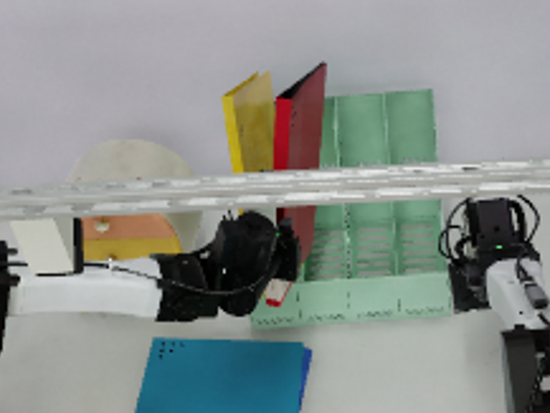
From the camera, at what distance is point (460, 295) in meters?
1.48

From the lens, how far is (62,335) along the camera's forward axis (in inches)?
73.86

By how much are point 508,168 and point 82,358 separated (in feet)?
3.79

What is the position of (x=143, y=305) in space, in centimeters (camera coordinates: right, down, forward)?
(-15.8, 11.8, 136.6)

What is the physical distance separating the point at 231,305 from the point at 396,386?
0.39 meters

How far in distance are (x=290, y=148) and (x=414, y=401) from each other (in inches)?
16.90

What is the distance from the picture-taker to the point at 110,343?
1845mm

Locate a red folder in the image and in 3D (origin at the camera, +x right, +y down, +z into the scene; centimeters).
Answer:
(297,143), at (3.2, -8.9, 157.5)

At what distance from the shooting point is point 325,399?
1.68 m

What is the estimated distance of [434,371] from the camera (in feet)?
5.57

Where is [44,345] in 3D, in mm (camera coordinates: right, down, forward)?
(-375, 226, 1862)

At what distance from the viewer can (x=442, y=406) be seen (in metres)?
1.64

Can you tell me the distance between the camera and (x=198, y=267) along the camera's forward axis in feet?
4.63

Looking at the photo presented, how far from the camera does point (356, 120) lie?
6.146 feet

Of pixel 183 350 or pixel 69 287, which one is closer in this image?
pixel 69 287

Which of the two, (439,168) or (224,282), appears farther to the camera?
(224,282)

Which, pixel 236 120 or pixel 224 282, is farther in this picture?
pixel 236 120

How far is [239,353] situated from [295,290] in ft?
0.43
